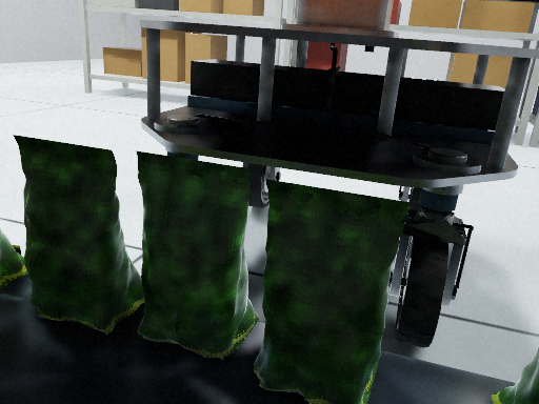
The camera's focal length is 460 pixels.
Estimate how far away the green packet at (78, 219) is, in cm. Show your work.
Actual size ≈ 19.4 cm
Opposite edges: (71, 144), (88, 325)
Apparent size = √((88 − 71)² + (325 − 144)²) = 182 px
Distance = focal length × actual size / apparent size = 460 × 19.4 / 182 = 49.0 cm
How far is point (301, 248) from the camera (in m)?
0.396
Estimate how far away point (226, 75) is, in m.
0.850
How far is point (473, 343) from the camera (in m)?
0.682
